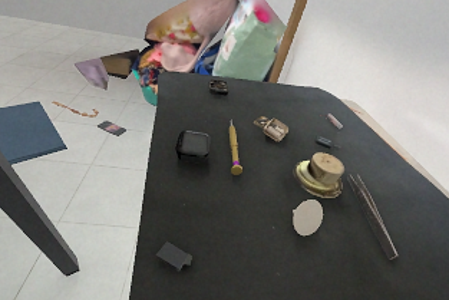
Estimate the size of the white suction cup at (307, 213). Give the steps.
Physical span ≈ 3.9 cm
Edge pixels: (307, 199), (307, 235)
Apparent span = 235 − 199 = 36 px
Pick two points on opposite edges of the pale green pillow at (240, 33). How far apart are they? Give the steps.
Physical span ≈ 23.4 cm
Edge pixels: (229, 19), (261, 57)
Apparent span = √((261 − 229)² + (57 − 19)²) = 50 px
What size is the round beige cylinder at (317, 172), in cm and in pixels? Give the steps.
Physical span ≈ 5.5 cm
Edge pixels: (316, 195), (319, 152)
Apparent span = √((319 − 316)² + (195 − 152)²) = 43 px
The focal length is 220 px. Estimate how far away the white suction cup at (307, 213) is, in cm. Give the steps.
Depth = focal length × physical span ÷ apparent span = 220 × 3.9 ÷ 36 = 23.8 cm
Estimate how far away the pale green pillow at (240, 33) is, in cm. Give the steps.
Depth = focal length × physical span ÷ apparent span = 220 × 23.4 ÷ 50 = 103.0 cm
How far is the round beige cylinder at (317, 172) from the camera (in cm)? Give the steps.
Depth = focal length × physical span ÷ apparent span = 220 × 5.5 ÷ 43 = 28.1 cm
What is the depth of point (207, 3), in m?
1.05
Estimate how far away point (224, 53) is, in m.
1.10
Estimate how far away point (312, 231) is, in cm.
22.7
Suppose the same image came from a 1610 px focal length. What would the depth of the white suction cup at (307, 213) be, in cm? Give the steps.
Depth = focal length × physical span ÷ apparent span = 1610 × 3.9 ÷ 36 = 174.4 cm
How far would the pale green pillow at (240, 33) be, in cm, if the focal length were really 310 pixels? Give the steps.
Depth = focal length × physical span ÷ apparent span = 310 × 23.4 ÷ 50 = 145.1 cm
